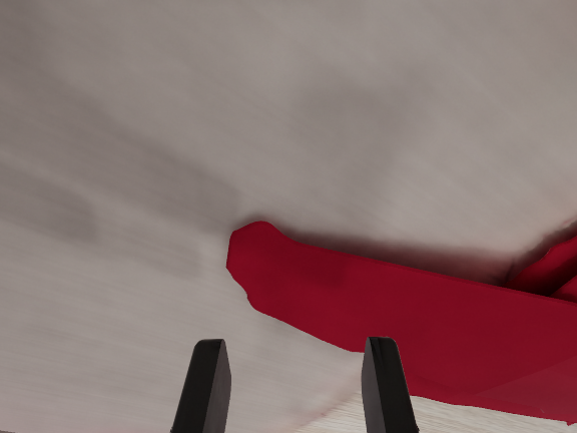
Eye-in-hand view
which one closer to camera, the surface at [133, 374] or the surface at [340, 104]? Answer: the surface at [340, 104]
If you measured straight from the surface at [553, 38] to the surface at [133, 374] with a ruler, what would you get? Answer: approx. 188 mm
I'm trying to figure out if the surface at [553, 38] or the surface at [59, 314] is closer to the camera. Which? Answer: the surface at [553, 38]
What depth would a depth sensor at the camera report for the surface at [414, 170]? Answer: approx. 96 mm
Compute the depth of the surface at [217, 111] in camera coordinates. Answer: approx. 84 mm
